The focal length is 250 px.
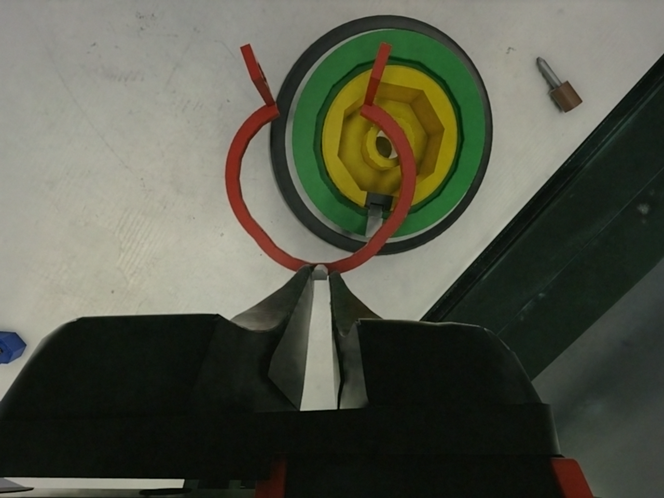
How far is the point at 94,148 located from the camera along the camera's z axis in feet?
0.719

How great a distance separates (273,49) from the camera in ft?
0.674

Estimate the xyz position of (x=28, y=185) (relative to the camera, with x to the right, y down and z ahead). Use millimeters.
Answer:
(-269, -56, 225)

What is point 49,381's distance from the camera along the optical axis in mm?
28

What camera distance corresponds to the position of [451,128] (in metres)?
0.158

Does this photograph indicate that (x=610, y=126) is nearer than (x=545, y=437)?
No

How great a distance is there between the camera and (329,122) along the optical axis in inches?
6.11

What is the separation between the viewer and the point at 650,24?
209mm

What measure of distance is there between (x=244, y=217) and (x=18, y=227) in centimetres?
25.0

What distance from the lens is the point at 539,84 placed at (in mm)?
218

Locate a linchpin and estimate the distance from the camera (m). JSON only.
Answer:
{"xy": [566, 99], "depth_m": 0.210}

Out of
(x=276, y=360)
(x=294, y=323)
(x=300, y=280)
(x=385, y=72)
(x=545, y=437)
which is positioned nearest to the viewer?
(x=545, y=437)

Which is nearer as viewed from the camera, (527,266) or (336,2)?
(336,2)

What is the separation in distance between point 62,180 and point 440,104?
1.032 feet

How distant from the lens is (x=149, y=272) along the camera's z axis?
0.247m

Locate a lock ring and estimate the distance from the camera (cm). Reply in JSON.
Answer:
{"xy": [256, 234], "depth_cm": 15.1}

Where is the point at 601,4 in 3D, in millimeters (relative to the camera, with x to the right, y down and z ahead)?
(218, -198, 205)

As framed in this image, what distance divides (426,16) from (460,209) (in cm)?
15.9

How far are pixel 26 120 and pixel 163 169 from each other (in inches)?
4.46
